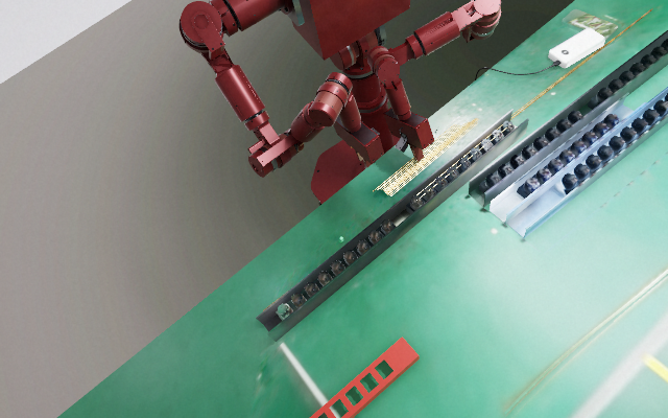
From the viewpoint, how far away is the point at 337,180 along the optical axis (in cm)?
197.6

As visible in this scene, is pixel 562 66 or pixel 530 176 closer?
pixel 530 176

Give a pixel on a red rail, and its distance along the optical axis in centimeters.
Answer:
(400, 364), 103.4 centimeters

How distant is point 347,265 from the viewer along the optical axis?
1180 millimetres

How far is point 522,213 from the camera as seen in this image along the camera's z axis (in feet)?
3.890

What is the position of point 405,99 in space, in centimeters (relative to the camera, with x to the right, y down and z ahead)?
(18.2, -27.8, 116.8)

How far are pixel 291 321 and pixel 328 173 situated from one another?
3.195 ft

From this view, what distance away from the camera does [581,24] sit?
145.9cm

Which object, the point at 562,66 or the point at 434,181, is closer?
the point at 434,181

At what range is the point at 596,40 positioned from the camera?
4.560 ft

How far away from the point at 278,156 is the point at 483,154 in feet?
1.853

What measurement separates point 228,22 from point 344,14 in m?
0.297

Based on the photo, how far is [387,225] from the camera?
3.873ft

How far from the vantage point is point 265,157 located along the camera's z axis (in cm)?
113.6

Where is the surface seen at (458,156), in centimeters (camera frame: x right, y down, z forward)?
(34.4, -14.5, 126.3)

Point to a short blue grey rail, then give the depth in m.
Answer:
(550,164), 1.181 m

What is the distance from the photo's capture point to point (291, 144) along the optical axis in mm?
1169

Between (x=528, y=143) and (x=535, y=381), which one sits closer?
(x=535, y=381)

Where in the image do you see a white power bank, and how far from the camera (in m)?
(574, 47), 1.393 m

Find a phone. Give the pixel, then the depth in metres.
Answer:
(594, 22), 1.452 metres

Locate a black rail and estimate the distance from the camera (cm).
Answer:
(328, 276), 114.9 cm

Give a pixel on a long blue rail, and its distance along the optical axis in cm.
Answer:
(635,131), 120.1 cm

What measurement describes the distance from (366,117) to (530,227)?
0.659m
